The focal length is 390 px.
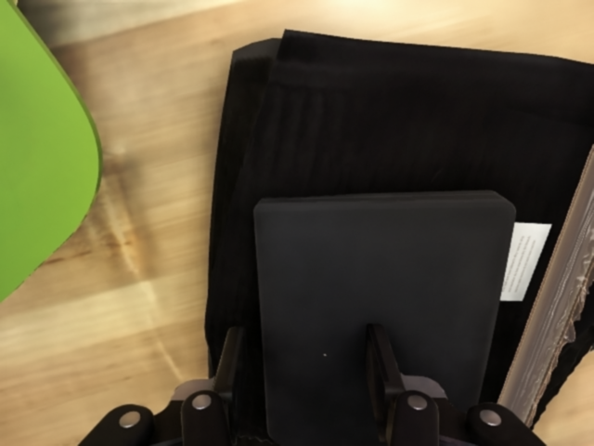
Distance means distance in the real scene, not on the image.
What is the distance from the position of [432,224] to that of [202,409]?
9.6 cm

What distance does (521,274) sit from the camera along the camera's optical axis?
0.17 m

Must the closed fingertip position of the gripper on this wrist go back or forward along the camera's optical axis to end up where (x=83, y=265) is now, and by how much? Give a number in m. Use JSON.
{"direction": "forward", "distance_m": 0.023}

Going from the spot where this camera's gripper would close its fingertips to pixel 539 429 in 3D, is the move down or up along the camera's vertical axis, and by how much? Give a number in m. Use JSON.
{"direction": "down", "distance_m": 0.085}

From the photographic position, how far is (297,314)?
155 mm

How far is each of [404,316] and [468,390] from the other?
1.89 inches

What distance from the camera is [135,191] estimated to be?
0.579 ft

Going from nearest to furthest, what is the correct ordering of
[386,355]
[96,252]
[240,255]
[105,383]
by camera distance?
1. [386,355]
2. [240,255]
3. [96,252]
4. [105,383]

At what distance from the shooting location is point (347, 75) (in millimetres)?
131

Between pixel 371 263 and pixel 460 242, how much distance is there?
0.03 meters

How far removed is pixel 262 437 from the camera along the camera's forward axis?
0.20 meters

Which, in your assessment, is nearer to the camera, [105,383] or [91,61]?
[91,61]

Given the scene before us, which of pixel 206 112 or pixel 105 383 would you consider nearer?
pixel 206 112

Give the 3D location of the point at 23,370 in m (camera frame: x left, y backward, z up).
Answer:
(0.138, -0.199, -0.074)

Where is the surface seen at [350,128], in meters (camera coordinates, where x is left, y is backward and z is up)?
(-0.019, -0.141, 0.034)

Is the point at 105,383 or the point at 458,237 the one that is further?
the point at 105,383

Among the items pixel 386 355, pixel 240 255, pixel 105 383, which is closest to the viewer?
pixel 386 355

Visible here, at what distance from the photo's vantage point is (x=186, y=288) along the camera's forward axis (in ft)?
0.64

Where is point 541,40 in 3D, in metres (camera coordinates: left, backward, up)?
(-0.109, -0.176, 0.081)

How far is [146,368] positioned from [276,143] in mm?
142

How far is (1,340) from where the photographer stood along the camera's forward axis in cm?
19.2

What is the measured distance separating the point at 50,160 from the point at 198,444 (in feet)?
0.26

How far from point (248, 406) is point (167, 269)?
0.255ft

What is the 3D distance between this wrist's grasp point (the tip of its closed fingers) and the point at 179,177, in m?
0.09

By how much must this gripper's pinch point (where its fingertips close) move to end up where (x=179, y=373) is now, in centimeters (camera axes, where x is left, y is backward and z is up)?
(6.6, -4.9, -3.2)

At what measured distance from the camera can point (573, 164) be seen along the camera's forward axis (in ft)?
0.51

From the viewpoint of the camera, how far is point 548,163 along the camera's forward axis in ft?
0.51
